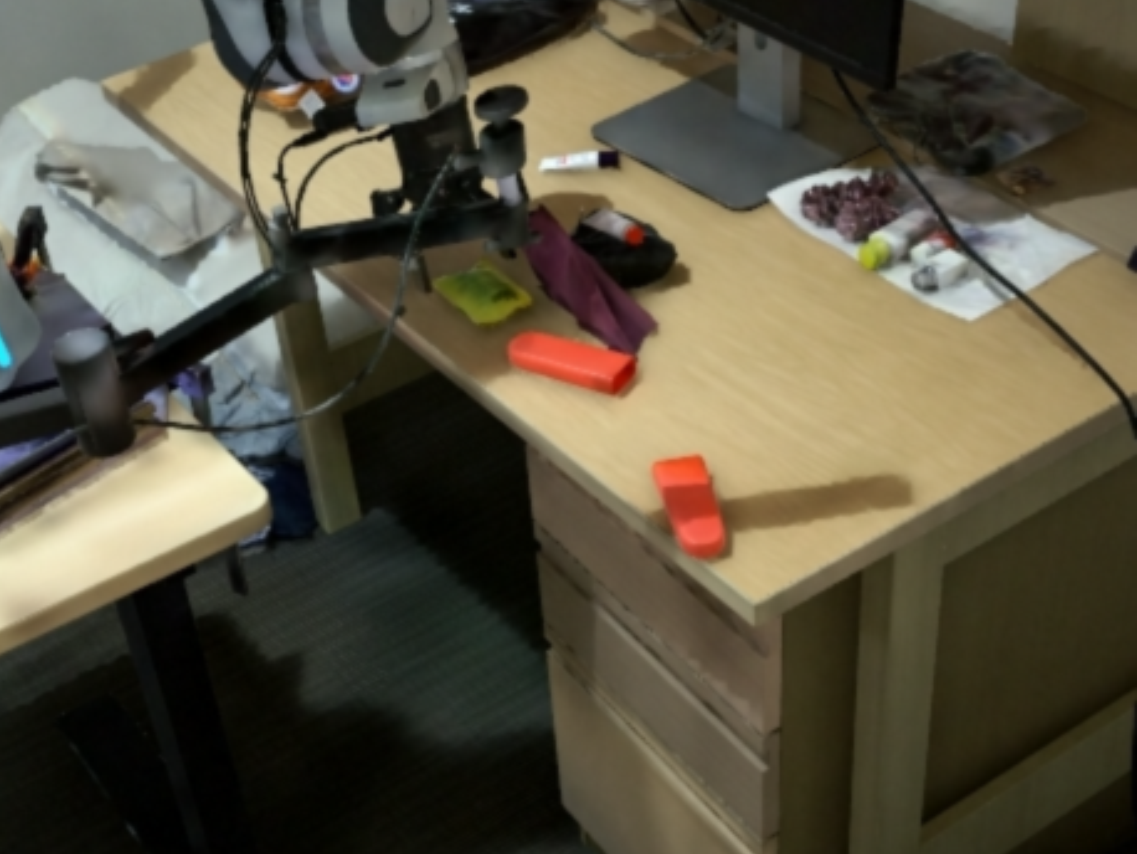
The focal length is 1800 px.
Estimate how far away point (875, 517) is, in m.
1.427
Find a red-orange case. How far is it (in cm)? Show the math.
Pixel: (562, 366)
Endpoints: (509, 345), (630, 378)
Apparent span = sqrt((630 - 509)^2 + (378 - 345)^2) = 125 px
Real span: about 11.4 cm
Depth = focal length * real span / apparent span = 1800 * 11.4 / 125 = 164.2 cm
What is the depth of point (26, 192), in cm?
276.2
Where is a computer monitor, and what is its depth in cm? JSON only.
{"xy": [763, 105], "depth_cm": 189.7}
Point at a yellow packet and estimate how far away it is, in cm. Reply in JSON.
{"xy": [490, 289], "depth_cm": 169.6}
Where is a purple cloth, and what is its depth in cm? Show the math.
Pixel: (621, 331)
Endpoints: (562, 307), (602, 268)
Apparent span = sqrt((602 - 562)^2 + (307 - 268)^2) = 56 px
Real span: about 5.1 cm
Depth = focal length * real span / apparent span = 1800 * 5.1 / 56 = 163.9 cm
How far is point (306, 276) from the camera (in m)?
1.225
